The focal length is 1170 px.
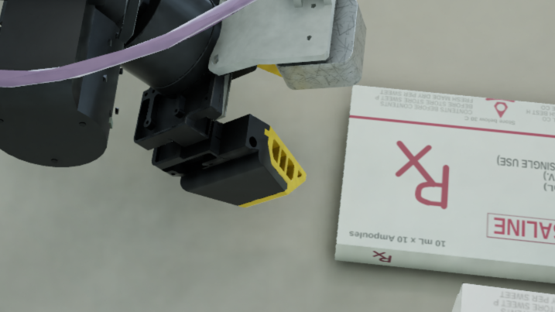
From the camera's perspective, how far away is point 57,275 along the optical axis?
704 mm

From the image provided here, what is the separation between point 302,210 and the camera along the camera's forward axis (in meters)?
0.72

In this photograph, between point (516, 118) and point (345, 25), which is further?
point (516, 118)

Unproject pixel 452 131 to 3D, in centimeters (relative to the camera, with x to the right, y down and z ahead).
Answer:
(10.8, -1.5, 72.5)

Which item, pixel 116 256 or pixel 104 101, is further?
pixel 116 256

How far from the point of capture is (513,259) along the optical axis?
2.236 ft

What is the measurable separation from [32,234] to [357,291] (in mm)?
201

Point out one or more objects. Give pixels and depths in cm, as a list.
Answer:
- medicine box (477, 207): 69.8 cm

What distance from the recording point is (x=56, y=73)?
0.47m

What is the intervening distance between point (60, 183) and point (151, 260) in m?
0.08

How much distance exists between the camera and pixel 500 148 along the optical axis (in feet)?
2.36

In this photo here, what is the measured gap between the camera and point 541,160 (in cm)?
71.4

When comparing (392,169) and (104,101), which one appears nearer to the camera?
(104,101)

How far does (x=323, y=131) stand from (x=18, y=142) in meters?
0.25

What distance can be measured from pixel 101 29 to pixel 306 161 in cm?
22.4

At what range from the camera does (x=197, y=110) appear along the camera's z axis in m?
0.61

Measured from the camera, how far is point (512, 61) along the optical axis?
0.78m

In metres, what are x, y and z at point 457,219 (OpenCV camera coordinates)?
(0.106, 0.038, 0.695)
